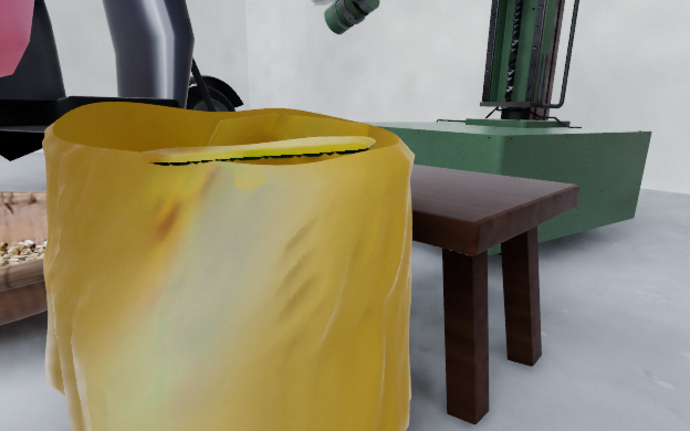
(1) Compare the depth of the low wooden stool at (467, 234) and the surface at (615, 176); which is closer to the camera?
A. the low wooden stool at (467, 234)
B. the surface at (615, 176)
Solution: A.
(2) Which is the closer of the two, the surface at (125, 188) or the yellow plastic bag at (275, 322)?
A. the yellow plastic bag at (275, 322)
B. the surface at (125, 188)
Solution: A.
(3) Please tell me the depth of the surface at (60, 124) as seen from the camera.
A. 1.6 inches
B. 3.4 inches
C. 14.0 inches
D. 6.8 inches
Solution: C.
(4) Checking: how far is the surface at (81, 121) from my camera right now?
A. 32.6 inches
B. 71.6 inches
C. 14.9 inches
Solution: C.
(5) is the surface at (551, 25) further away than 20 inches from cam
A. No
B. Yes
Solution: B.
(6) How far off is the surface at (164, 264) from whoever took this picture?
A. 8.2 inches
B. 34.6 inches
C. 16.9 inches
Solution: A.
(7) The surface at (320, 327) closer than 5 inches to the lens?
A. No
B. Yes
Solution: A.
